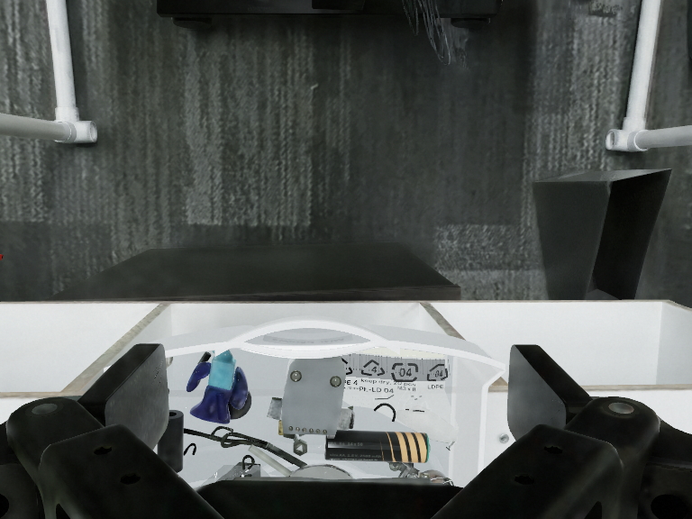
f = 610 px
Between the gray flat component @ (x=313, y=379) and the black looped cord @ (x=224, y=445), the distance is 5.6 centimeters.
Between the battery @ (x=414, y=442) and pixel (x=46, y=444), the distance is 21.8 centimeters.
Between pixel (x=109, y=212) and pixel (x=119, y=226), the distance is 3.4 centimeters.
